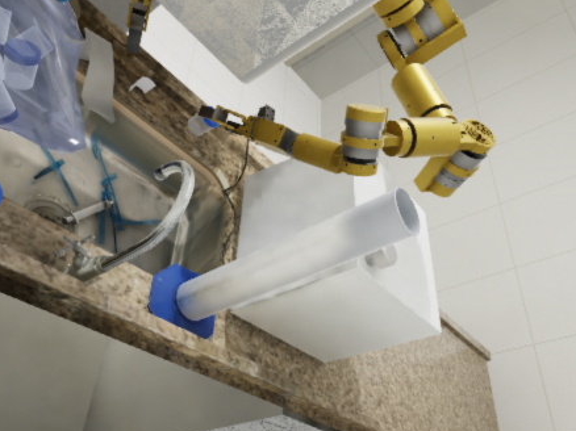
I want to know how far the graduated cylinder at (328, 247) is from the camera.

approx. 2.4 ft

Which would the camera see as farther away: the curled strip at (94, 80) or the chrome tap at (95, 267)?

the curled strip

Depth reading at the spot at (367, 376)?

approx. 4.4 ft

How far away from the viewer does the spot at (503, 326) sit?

approx. 7.2 ft

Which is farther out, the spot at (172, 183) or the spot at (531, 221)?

the spot at (531, 221)

